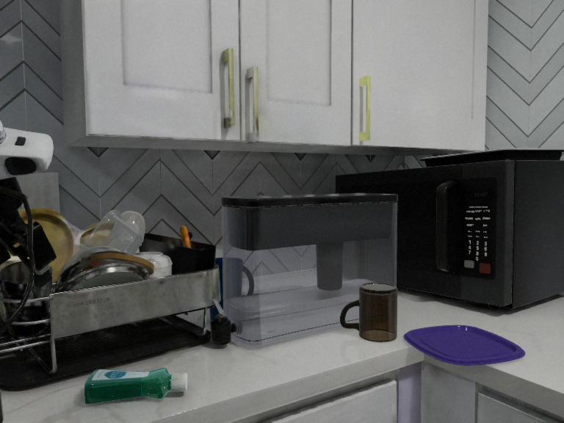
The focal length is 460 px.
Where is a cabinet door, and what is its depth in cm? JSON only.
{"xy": [297, 69], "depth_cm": 102.4}
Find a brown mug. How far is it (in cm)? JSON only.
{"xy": [374, 325], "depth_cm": 82.9}
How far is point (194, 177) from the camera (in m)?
1.251
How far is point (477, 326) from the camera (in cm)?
91.7
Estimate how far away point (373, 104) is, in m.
1.151
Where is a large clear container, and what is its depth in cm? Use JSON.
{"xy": [322, 266], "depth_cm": 86.4}
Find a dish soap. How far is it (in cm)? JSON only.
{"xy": [120, 382], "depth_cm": 60.6}
